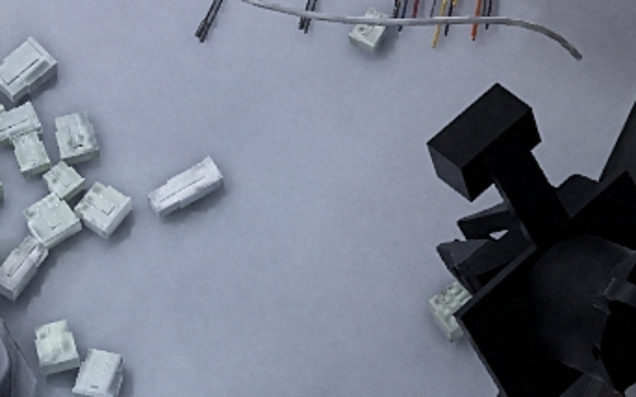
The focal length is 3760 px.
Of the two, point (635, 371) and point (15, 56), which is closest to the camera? point (635, 371)
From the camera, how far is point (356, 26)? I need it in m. about 1.84 m
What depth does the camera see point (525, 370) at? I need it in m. about 1.64 m
